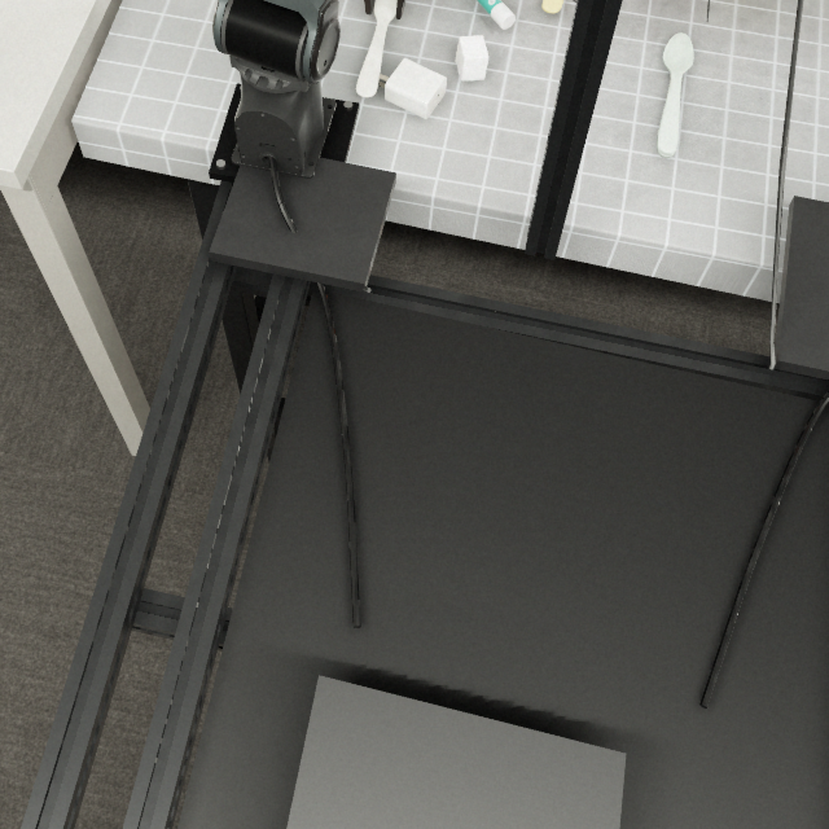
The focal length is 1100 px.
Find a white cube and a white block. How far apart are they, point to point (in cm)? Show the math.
White cube: pixel (472, 51), depth ≈ 115.3 cm
White block: pixel (421, 87), depth ≈ 113.8 cm
Gap across the image ≈ 6.8 cm
Depth gap = 115.3 - 113.8 = 1.5 cm
Distance = √(gap across the image² + depth gap²) = √(6.8² + 1.5²) = 7.0 cm
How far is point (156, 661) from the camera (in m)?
1.629
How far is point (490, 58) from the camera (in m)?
1.195
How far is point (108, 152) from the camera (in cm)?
117.4
